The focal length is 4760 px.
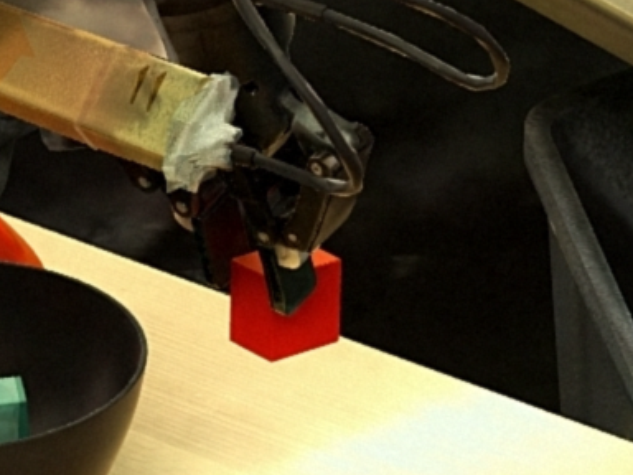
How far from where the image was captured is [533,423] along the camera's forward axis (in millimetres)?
2020

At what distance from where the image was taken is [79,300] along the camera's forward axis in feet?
6.528

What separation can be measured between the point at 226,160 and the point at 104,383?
27.6 cm

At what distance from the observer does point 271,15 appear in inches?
70.91

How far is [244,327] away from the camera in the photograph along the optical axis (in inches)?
75.55

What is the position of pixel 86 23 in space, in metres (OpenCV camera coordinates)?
(-0.085, -0.079, 1.765)

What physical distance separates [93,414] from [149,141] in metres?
0.193

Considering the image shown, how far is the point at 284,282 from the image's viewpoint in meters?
1.888

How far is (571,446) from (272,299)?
17.6cm

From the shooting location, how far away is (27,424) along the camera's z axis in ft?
6.429

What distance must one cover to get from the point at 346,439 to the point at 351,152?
380 mm

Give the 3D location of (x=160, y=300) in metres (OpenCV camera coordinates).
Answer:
(-0.069, 0.028, 2.120)

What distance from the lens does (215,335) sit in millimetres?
2090

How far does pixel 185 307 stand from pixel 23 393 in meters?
0.169

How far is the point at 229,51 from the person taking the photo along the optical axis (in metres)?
1.795

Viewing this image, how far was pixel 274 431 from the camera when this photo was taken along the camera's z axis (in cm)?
201.1

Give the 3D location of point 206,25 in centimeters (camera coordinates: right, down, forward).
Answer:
(-4.1, -7.9, 178.5)
